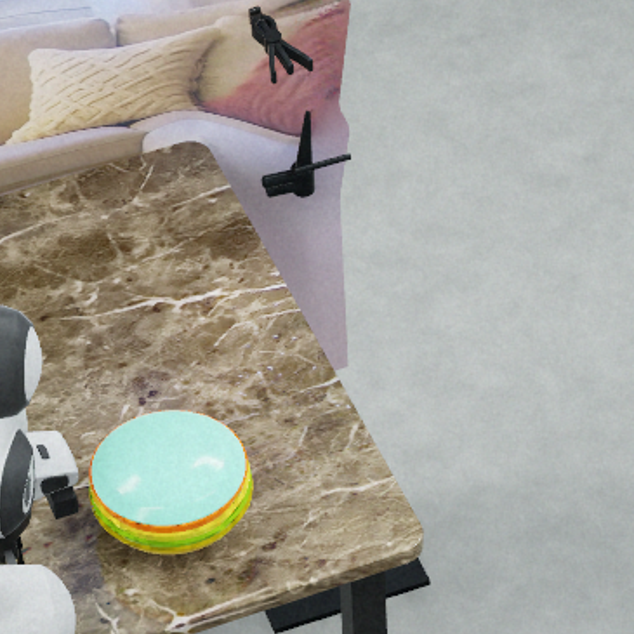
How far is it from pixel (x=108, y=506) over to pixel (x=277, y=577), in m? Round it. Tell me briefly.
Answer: Estimated: 0.2 m.
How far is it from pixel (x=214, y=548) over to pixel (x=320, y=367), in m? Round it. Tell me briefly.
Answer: Estimated: 0.3 m.
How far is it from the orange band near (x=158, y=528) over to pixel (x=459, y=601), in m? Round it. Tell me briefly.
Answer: Estimated: 1.0 m.
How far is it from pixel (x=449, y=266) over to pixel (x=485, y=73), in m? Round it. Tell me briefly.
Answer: Estimated: 0.4 m.
